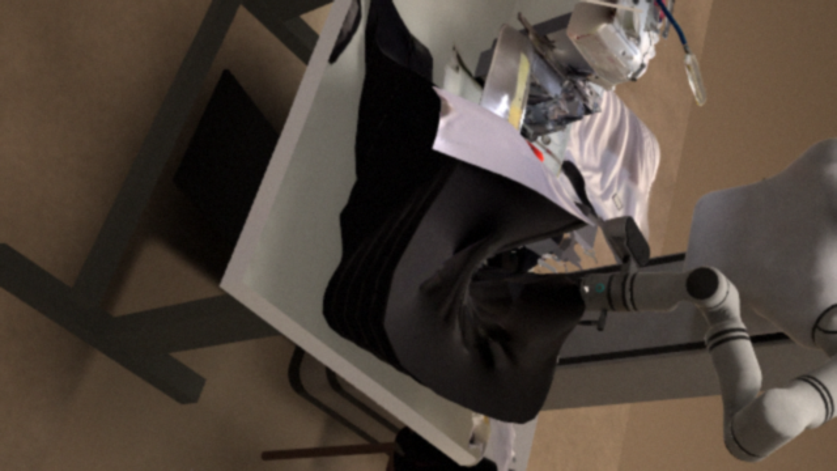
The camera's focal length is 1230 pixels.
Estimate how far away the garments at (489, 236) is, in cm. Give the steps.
Physical span ≈ 38.4 cm
Edges: (464, 408), (506, 120)
Span in the image = sqrt((506 - 464)^2 + (408 - 120)^2) = 291 px
Distance from the camera = focal length * physical span / span in the image = 1230 * 38.4 / 291 = 162.3 cm
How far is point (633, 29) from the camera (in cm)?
185.4
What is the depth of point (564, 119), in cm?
203.6
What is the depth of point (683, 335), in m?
2.15
